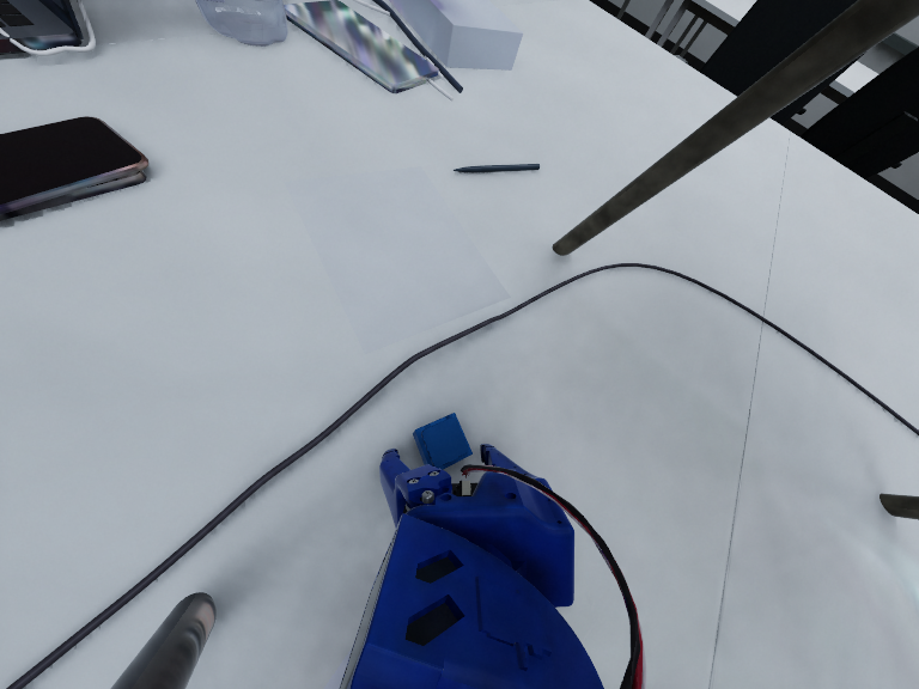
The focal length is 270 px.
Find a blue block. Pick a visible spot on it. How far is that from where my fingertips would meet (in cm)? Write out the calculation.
Where the fingertips would meet: at (462, 449), depth ≈ 19.9 cm
Blue block: at (438, 452), depth ≈ 18.3 cm
Ahead = object depth − fingertip depth = 18.3 − 19.9 = -1.6 cm
Right of the fingertips ≈ -1.6 cm
Down from the fingertips ≈ -0.3 cm
Total distance = √(ahead² + right² + down²) = √((-1.6)² + (-1.6)² + (-0.3)²) = 2.3 cm
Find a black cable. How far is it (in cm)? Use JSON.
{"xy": [157, 572], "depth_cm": 14.3}
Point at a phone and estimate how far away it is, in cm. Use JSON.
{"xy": [78, 141], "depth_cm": 22.6}
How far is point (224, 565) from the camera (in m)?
0.153
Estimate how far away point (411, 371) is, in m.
0.227
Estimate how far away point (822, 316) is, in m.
0.426
